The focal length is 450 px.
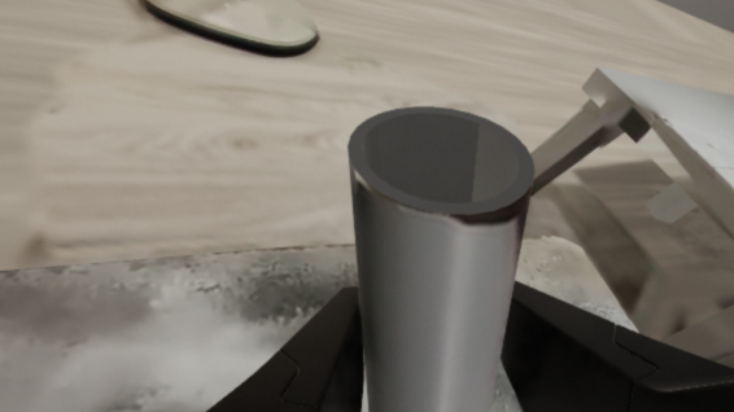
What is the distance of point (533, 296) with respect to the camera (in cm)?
9.1

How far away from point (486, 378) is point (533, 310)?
0.065ft

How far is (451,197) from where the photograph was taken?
0.096m

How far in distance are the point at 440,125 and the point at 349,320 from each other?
4.1cm

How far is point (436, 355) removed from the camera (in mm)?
84

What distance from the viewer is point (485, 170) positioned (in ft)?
0.284

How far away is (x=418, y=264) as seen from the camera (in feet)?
0.240

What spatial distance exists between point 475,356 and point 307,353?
33 millimetres

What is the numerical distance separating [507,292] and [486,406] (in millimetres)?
35

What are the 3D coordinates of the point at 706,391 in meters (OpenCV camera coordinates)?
(0.035, 0.019, 0.046)

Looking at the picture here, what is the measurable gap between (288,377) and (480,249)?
3.4cm

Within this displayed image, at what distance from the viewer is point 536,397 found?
0.277 feet

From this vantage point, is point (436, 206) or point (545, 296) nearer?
point (436, 206)

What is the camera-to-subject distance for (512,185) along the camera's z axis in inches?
2.75

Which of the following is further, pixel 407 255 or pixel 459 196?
pixel 459 196

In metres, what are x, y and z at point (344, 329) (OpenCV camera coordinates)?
(-0.004, 0.022, 0.081)

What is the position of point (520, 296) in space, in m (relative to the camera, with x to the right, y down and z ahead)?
(0.032, 0.018, 0.091)

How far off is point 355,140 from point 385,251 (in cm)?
2.1

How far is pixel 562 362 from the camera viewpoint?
74 millimetres

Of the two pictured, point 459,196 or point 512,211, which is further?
point 459,196

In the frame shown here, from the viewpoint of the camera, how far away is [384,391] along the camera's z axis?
0.101 meters
